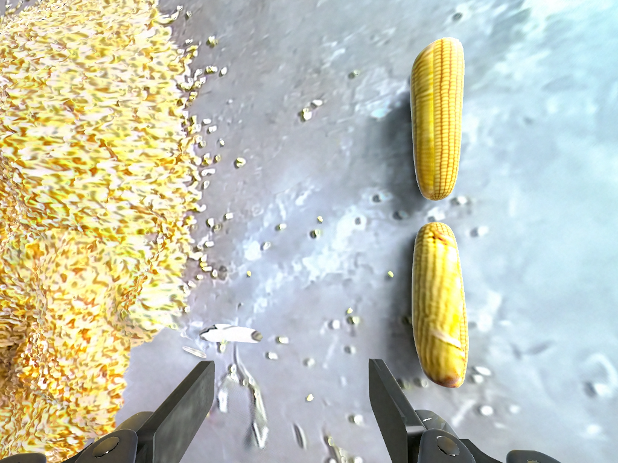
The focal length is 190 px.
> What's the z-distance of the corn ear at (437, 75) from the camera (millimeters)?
229 millimeters
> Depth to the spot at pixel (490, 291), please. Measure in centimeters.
26.2 centimeters
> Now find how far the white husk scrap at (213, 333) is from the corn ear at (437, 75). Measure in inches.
18.7 inches
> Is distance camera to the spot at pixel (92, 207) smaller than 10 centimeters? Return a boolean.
False
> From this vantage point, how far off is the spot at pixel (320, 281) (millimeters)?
296 millimeters
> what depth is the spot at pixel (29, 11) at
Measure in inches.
17.3 inches
